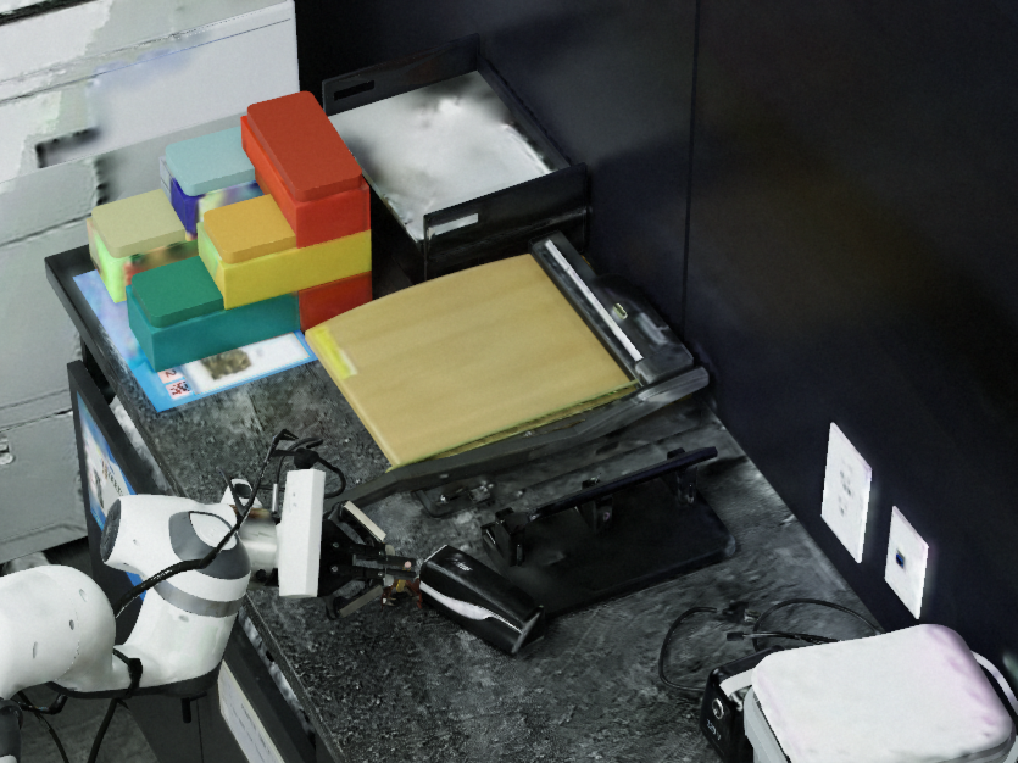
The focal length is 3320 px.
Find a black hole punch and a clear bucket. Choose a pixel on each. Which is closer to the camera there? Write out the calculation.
Black hole punch: at (678, 532), depth ≈ 381.2 cm
Clear bucket: at (866, 733), depth ≈ 325.6 cm
Compare the depths: 325.6 < 381.2
Answer: clear bucket
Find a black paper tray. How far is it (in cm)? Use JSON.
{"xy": [509, 234], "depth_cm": 410.5}
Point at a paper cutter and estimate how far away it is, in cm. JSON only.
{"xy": [509, 401], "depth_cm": 392.2}
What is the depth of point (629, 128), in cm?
394.2
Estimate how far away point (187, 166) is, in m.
4.091
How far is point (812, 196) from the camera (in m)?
3.536
